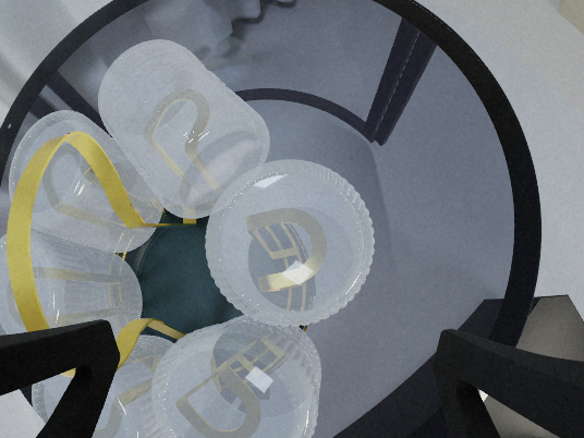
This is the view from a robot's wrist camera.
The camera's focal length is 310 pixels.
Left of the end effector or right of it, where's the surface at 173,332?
left
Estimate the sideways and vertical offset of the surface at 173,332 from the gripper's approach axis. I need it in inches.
2.9 in left; 2.6 in down
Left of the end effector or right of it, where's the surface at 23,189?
left
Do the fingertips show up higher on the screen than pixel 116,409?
yes
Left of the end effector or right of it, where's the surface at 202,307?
left
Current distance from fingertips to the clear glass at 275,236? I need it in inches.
2.3 in
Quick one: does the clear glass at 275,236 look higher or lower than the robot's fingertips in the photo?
higher
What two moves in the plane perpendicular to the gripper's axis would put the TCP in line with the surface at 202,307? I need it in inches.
3.2 in left; 3.8 in down
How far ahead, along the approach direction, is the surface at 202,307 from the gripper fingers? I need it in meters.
0.175 m
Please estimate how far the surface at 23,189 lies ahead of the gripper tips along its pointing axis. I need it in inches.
0.5 in
